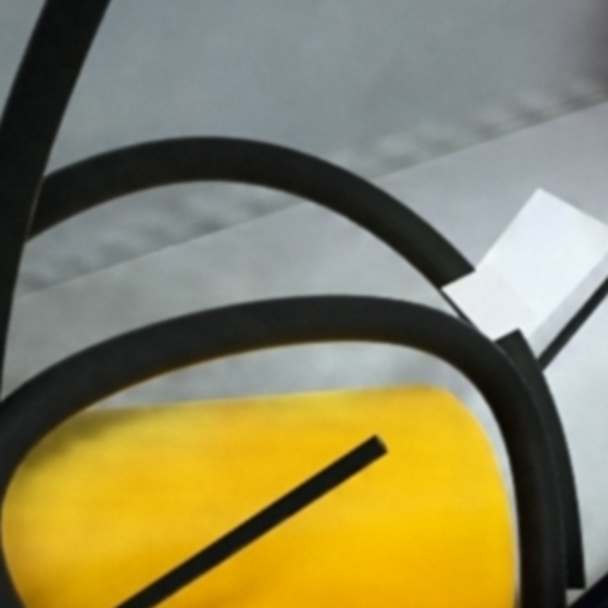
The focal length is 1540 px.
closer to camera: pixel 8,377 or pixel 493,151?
Pixel 8,377.
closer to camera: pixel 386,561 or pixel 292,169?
Pixel 386,561.
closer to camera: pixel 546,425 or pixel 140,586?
Pixel 140,586.
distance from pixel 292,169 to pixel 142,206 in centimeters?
8.8 centimeters.
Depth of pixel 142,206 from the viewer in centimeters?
27.7 centimeters.
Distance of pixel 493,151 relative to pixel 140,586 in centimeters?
18.4 centimeters.
